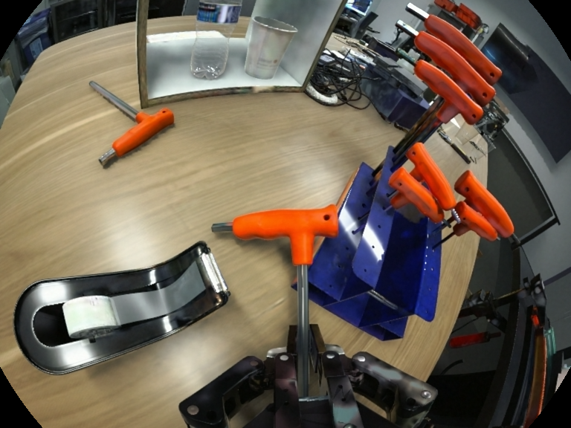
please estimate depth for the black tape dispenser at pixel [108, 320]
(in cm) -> 9.4 centimetres
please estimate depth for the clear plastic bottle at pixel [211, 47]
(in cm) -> 26.2 centimetres
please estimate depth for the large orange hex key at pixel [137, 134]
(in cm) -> 21.1 centimetres
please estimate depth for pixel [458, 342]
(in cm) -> 29.0 centimetres
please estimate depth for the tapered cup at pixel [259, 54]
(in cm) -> 31.5 centimetres
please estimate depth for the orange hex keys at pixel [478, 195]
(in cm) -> 13.1 centimetres
